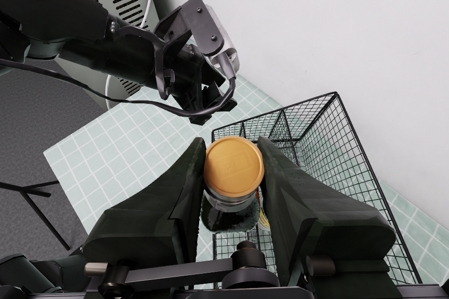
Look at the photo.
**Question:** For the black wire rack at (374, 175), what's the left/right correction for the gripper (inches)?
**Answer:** That's 8 inches right.

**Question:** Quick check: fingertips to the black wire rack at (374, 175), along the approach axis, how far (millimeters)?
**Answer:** It's 95 millimeters.

